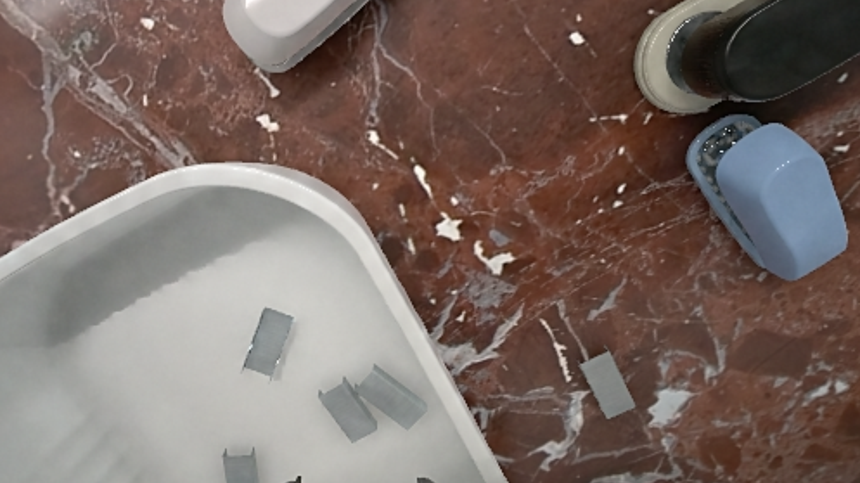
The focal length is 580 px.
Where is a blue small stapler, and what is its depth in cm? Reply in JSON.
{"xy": [784, 222], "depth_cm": 19.0}
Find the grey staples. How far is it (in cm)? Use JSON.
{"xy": [270, 343], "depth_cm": 24.1}
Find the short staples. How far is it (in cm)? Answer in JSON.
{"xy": [603, 379], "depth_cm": 23.8}
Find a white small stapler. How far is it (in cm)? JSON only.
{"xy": [269, 14], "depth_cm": 17.0}
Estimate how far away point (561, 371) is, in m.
0.245
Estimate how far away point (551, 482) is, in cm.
26.1
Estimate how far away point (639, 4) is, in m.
0.204
